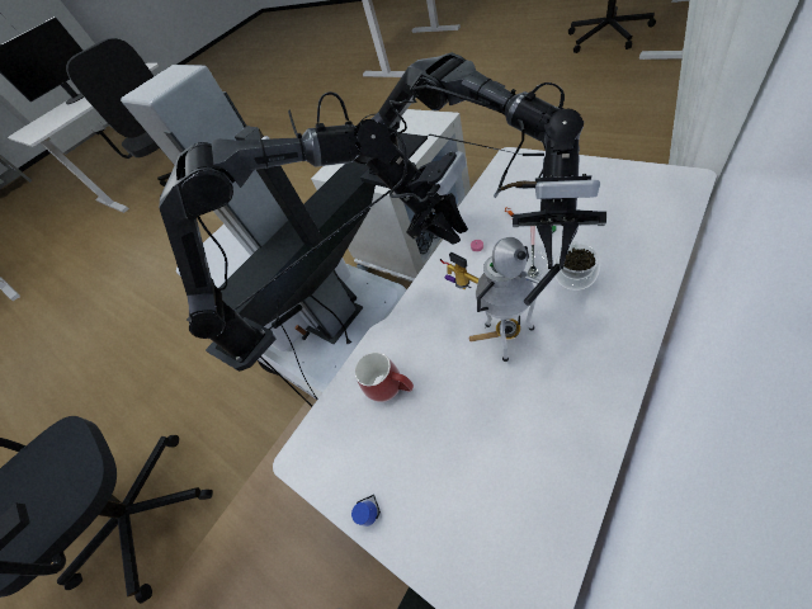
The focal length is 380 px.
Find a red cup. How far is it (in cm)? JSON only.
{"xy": [388, 378], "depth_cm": 79.6}
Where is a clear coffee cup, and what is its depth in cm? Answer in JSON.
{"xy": [576, 278], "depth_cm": 84.1}
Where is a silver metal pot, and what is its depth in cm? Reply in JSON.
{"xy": [503, 293], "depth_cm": 68.0}
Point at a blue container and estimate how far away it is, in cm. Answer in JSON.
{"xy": [362, 513], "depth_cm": 69.7}
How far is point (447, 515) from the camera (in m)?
0.690
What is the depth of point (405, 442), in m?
0.788
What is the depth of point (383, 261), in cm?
198.0
